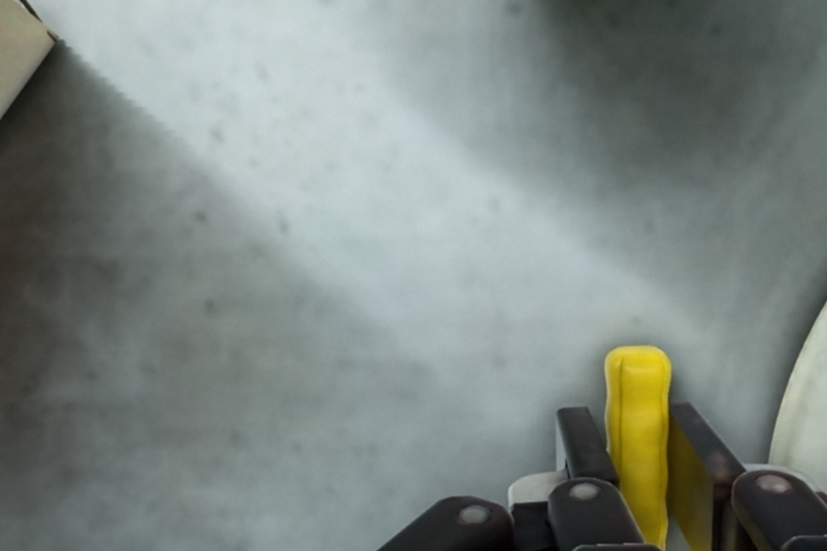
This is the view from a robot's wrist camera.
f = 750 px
How far must the arm move sideways so the gripper is aligned with point (297, 44)? I need it in mm. Leave out the unit. Use signs: + is left. Answer: 69
Robot, how far are your fingertips from point (423, 119)? I need it in mm. Leave out the unit. Answer: 83
Report the distance point (297, 44) lies ahead of the fingertips along the gripper's heading. I need it in mm. Leave out the unit. Answer: 6
Please tell me how far I should go up or down in the gripper's own frame to center on point (297, 44). I need it in mm. Leave out the unit. Positive means up. Answer: 84
